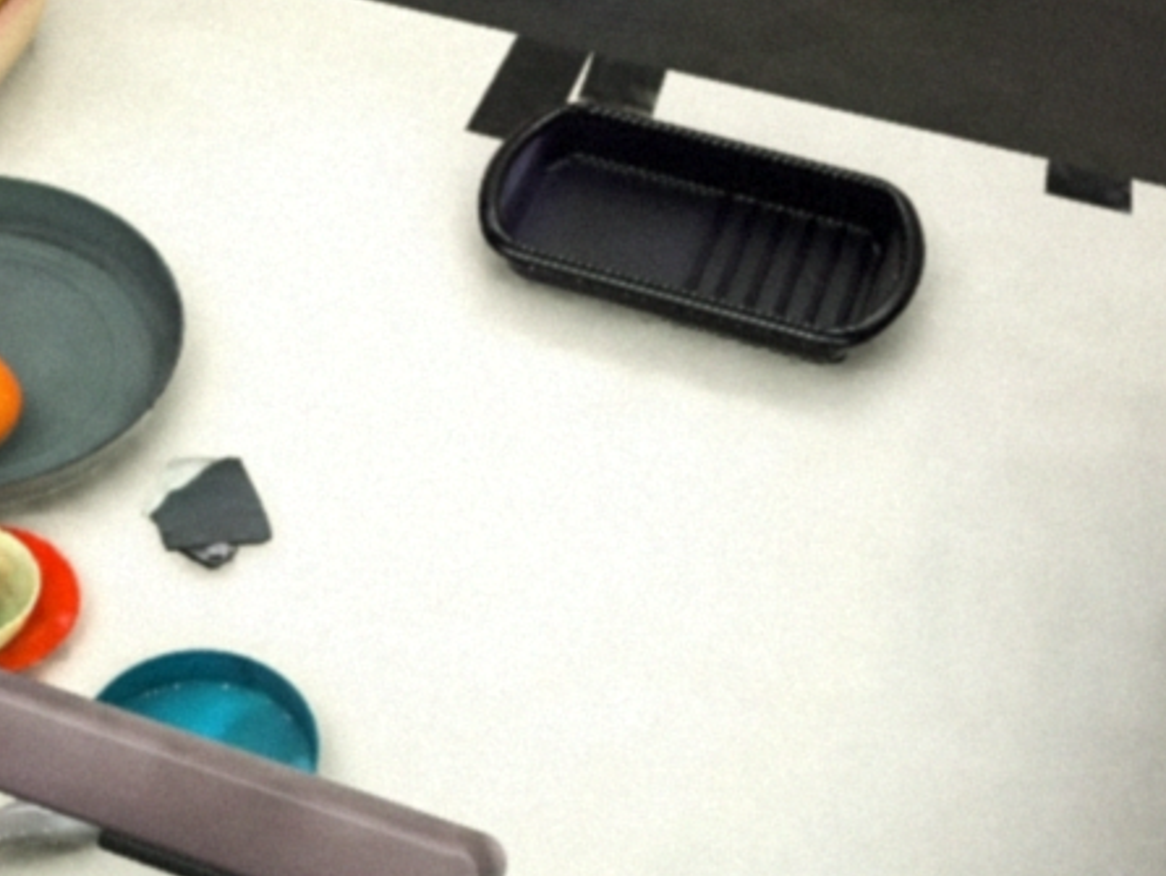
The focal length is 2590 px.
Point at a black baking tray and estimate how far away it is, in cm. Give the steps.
Location: (560, 181)
Endpoints: (486, 169), (916, 290)
Span in pixels = √((916 - 486)² + (290 - 169)²) = 447 px
Actual span ≈ 25.2 cm
Depth = focal length · actual span / span in pixels = 2590 · 25.2 / 447 = 146.0 cm
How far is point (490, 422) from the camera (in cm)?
140.3
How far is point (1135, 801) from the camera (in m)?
1.226
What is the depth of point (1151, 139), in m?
2.789
